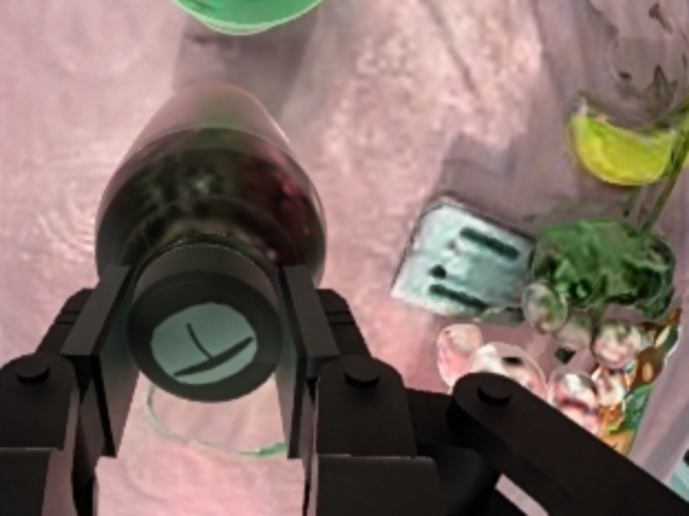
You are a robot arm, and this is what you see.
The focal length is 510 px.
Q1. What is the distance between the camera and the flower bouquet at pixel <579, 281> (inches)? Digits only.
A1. 11.6

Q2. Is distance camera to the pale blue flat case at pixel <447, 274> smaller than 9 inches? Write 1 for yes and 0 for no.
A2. 0

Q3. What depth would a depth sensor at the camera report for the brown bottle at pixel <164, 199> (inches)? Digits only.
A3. 4.0

